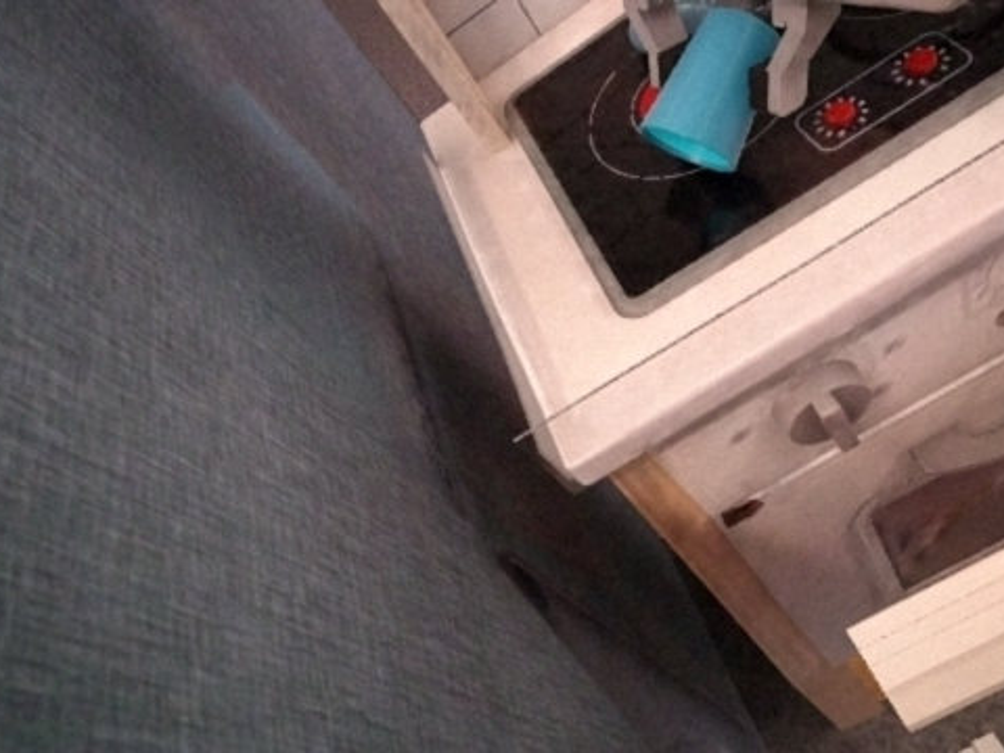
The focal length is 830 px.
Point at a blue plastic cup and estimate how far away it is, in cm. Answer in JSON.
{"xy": [697, 126], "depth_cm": 31.9}
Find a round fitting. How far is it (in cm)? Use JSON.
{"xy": [806, 402], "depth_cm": 34.7}
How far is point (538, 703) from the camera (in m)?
0.390
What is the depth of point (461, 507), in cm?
44.7
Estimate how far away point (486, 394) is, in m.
0.636
